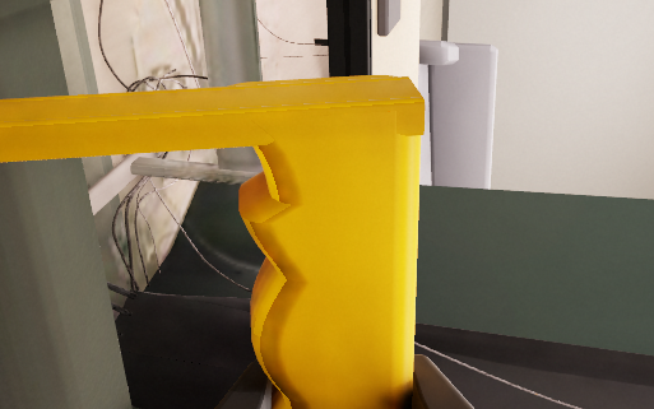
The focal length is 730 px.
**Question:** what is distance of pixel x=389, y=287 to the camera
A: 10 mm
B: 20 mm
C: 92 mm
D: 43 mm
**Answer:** C

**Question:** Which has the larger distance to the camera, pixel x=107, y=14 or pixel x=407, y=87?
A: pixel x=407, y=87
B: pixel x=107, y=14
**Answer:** B

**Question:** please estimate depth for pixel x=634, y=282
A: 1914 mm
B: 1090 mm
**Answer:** A

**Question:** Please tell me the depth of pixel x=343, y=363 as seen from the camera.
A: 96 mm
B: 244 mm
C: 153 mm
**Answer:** A

